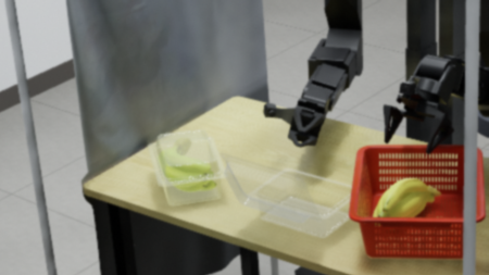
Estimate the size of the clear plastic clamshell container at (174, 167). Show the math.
Physical size ≈ 15.5 cm
Edges: (154, 172), (221, 161)
Size in pixels = sqrt((221 - 154)^2 + (172 - 161)^2) = 68 px
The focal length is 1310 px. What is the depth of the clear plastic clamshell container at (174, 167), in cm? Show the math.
Distance from the camera = focal length * physical size / size in pixels = 1310 * 15.5 / 68 = 298.6 cm
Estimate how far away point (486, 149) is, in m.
4.701
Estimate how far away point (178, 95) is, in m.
3.259
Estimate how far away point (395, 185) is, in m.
2.763
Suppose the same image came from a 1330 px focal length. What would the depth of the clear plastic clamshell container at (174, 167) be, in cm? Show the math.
Distance from the camera = focal length * physical size / size in pixels = 1330 * 15.5 / 68 = 303.2 cm
